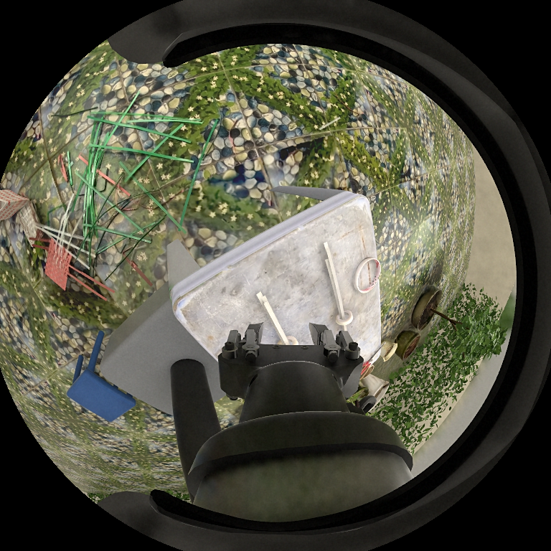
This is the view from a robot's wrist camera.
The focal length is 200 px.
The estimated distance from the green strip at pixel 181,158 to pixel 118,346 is 0.68 meters.
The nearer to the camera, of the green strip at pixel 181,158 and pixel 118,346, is pixel 118,346.
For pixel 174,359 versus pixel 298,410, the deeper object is pixel 174,359.
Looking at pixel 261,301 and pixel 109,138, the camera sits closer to pixel 261,301.
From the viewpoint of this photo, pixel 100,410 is 0.48 meters away.
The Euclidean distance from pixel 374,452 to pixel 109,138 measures 0.92 meters.
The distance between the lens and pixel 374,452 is 0.03 meters.
